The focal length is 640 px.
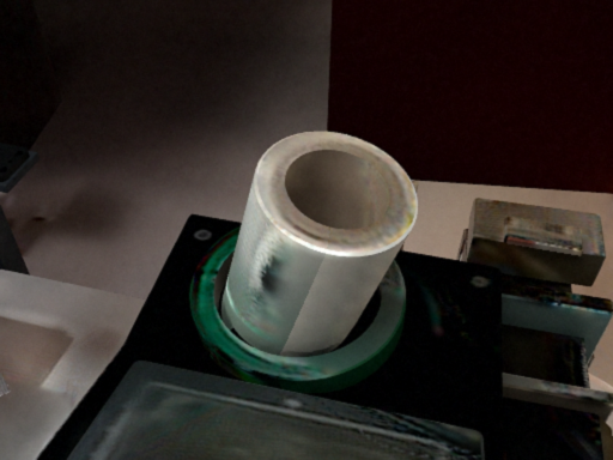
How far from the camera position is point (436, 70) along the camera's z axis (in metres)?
1.933

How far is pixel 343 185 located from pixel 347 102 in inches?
72.00

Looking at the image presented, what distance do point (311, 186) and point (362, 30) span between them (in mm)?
1714

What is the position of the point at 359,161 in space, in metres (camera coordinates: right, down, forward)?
(0.020, -0.026, 0.242)

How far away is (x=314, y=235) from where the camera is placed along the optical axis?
0.214 metres

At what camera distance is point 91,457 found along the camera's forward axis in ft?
0.694

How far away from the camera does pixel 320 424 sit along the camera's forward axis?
0.234m

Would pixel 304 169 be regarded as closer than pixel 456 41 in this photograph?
Yes

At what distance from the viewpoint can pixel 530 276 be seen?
1.075 ft

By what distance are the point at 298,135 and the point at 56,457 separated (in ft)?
0.464

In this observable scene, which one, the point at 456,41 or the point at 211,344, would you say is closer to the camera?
the point at 211,344

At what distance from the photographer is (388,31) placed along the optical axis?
6.115ft

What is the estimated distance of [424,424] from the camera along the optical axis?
0.239 meters

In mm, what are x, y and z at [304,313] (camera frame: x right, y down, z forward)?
(-1, 31, 240)

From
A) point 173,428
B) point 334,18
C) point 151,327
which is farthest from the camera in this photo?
point 334,18

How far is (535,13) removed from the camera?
1.788 metres

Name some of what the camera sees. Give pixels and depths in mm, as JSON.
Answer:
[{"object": "green tape roll", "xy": [207, 286], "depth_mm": 283}, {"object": "white tube", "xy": [317, 250], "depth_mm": 211}]

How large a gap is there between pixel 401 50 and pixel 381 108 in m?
0.205
